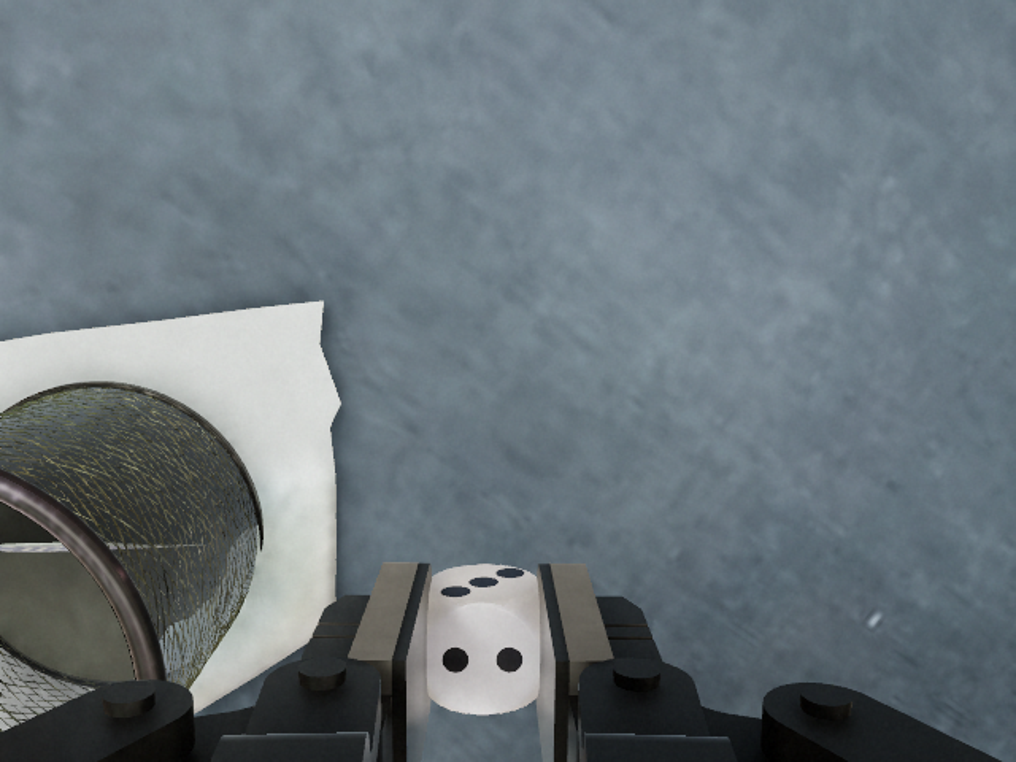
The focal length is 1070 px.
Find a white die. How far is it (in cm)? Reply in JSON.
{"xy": [502, 638], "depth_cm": 14.7}
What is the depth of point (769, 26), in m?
0.266
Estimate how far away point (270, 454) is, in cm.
27.8
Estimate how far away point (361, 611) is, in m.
0.143
